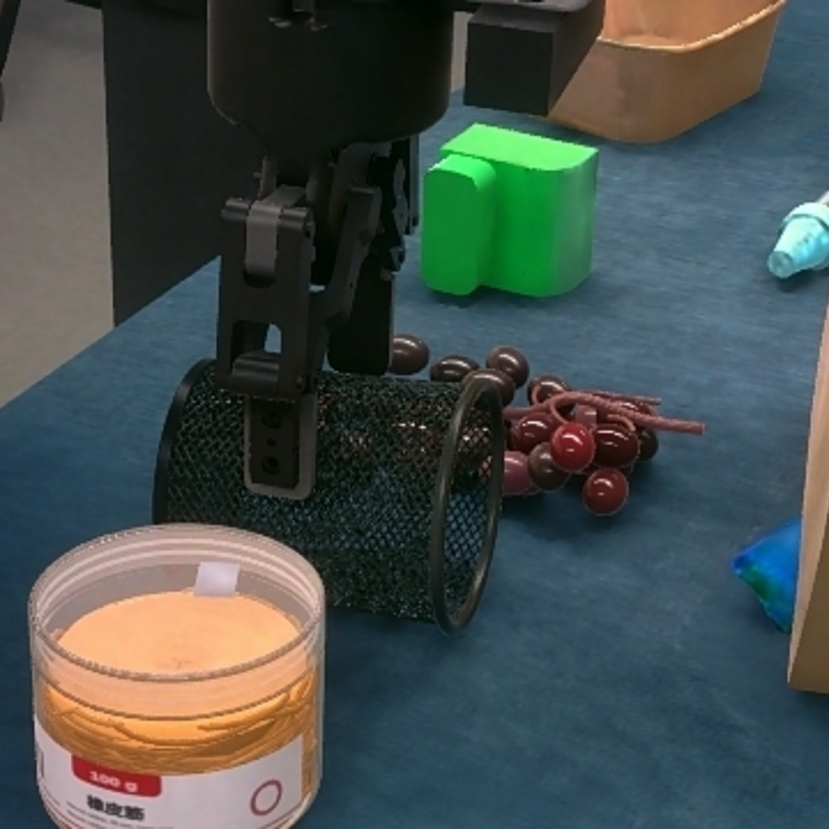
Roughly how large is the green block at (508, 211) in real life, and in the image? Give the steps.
Real size: about 8.0 cm
Edge pixels: (423, 206), (593, 217)
Size in the image = sqrt((593 - 423)^2 + (217 - 206)^2) = 170 px
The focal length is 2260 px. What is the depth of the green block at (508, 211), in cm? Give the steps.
Distance = focal length * real size / size in the image = 2260 * 8.0 / 170 = 106.4 cm
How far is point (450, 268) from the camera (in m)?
1.010
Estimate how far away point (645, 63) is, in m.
1.182
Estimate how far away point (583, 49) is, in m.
0.698
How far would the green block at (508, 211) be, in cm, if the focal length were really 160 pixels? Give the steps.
Distance = focal length * real size / size in the image = 160 * 8.0 / 170 = 7.5 cm
